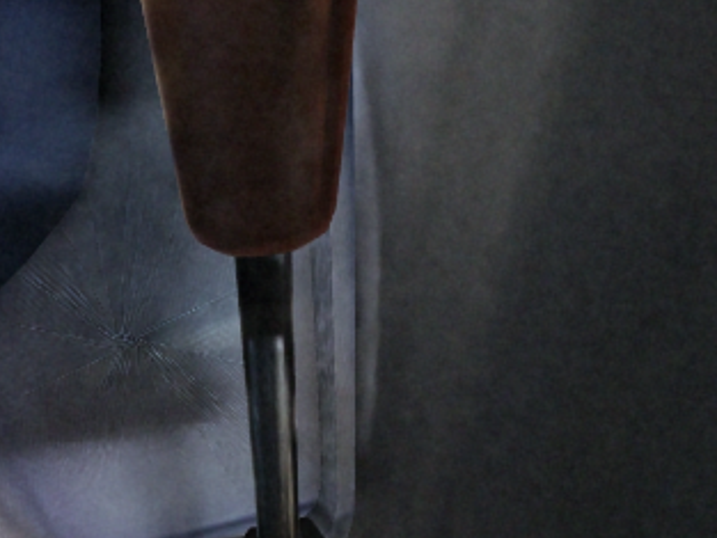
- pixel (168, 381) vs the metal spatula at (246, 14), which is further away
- The more distant is pixel (168, 381).
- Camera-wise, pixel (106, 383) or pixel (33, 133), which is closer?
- Pixel (33, 133) is the nearer one.
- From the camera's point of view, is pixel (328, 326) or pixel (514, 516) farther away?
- Probably pixel (514, 516).
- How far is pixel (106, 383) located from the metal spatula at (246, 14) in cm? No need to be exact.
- The distance is about 11cm.
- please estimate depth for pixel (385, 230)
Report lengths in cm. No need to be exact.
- Depth: 13cm.
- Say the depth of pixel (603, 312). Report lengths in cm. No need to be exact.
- Depth: 11cm.
